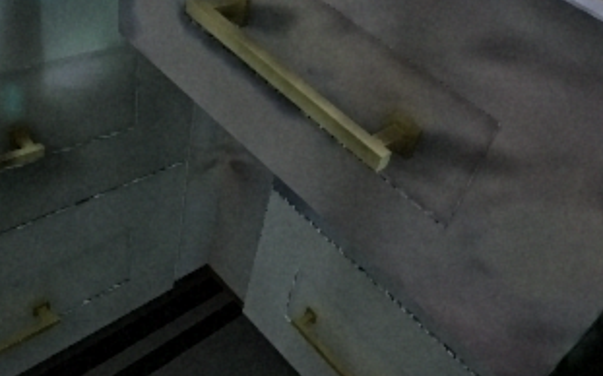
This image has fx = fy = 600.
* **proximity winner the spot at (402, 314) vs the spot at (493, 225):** the spot at (493, 225)
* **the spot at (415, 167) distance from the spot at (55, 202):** 50 centimeters
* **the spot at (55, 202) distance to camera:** 67 centimeters
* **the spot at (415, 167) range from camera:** 29 centimeters
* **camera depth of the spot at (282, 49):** 33 centimeters
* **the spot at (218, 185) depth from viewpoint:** 90 centimeters
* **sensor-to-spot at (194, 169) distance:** 84 centimeters
